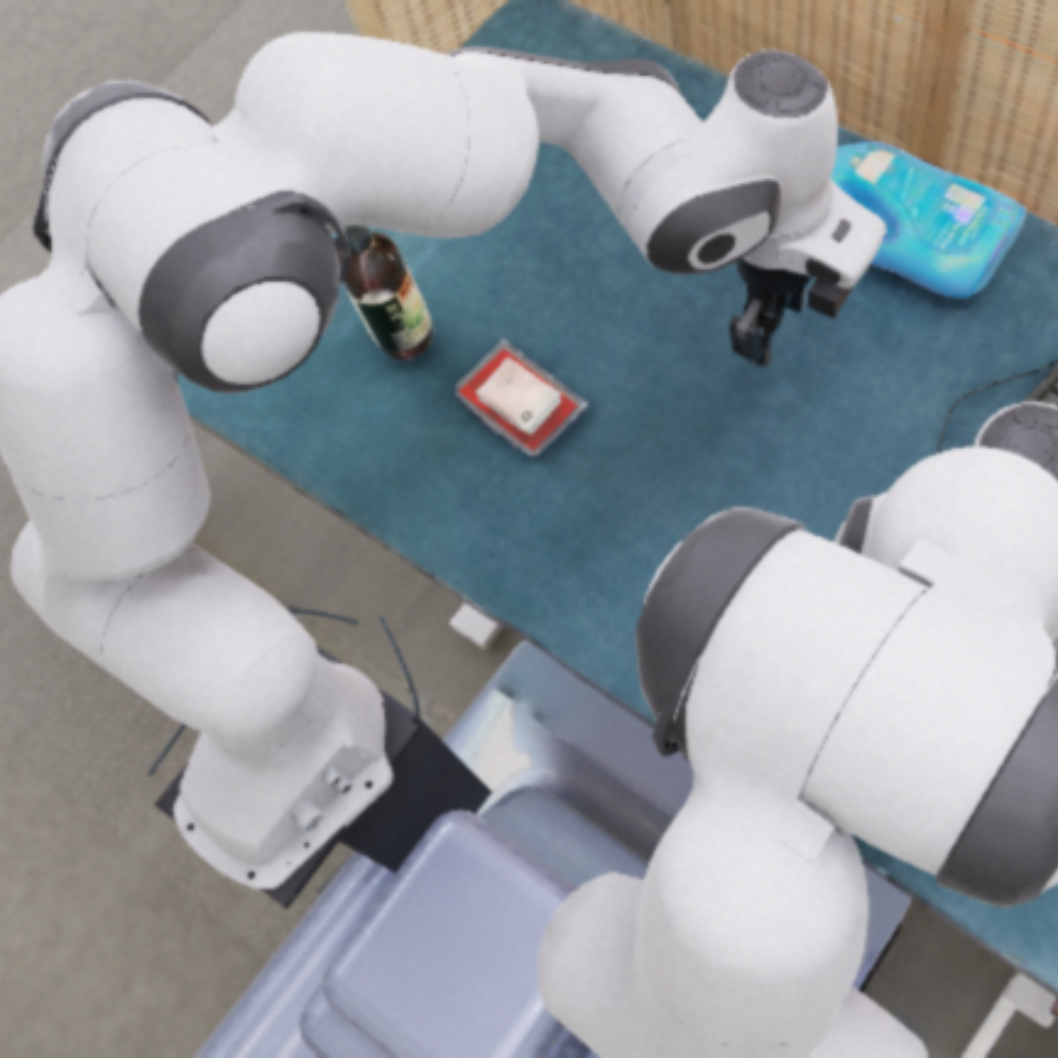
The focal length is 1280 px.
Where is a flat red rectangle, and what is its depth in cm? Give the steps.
Position in the image: (557, 417)
Edge pixels: (494, 431), (542, 369)
Size in pixels = √((542 − 494)² + (431 − 369)²) = 78 px
Actual size ≈ 8.6 cm
Depth = focal length × actual size / size in pixels = 1280 × 8.6 / 78 = 141.1 cm
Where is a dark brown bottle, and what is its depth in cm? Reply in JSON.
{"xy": [405, 331], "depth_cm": 136.1}
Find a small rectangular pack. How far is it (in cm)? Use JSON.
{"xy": [530, 412], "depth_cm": 133.4}
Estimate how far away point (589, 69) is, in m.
0.96
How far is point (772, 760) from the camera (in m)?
0.54
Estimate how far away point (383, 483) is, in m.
1.36
